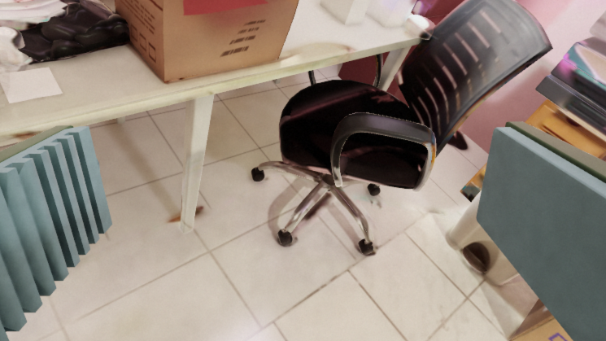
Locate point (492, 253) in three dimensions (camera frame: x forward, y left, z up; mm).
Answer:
(1522, -760, -333)

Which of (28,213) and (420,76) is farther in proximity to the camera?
(420,76)

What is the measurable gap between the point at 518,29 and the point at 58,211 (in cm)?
121.6

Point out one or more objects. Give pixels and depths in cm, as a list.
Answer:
- white sheet [22,80]: 66.6 cm
- black bag [94,33]: 76.2 cm
- black office chair [332,148]: 106.2 cm

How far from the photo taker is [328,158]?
1.129 metres

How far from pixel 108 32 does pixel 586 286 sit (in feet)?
2.974

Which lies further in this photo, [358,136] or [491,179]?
[358,136]

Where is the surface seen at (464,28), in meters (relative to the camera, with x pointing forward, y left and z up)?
(1.218, -0.519, 0.459)

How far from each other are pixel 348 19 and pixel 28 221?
1.234 meters

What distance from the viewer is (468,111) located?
1.026 m

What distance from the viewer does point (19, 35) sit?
67.3 cm

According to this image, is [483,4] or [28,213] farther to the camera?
[483,4]

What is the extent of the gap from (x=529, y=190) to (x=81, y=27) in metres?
0.911

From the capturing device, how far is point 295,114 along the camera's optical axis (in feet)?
3.996

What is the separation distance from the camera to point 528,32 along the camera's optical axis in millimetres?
983

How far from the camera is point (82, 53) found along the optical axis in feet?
2.488

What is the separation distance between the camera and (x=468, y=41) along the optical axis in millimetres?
1203

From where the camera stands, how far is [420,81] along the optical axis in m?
1.340
